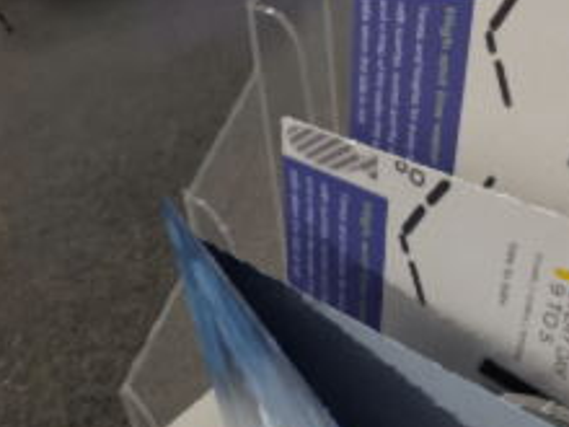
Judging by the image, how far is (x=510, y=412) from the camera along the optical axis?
86 mm

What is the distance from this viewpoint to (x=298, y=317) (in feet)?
0.38

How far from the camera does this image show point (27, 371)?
1.36 meters

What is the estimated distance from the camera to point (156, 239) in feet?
5.11

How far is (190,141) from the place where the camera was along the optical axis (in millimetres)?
1883

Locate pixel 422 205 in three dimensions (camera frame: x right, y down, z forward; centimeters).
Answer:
(3.4, -0.3, 12.1)

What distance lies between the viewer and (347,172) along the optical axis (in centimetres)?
13.6

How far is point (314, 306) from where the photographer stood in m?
0.11

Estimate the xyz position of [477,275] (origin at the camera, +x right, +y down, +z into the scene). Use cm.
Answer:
(4.6, 1.3, 11.8)

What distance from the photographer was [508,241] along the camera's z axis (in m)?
0.11

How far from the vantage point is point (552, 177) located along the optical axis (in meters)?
0.12
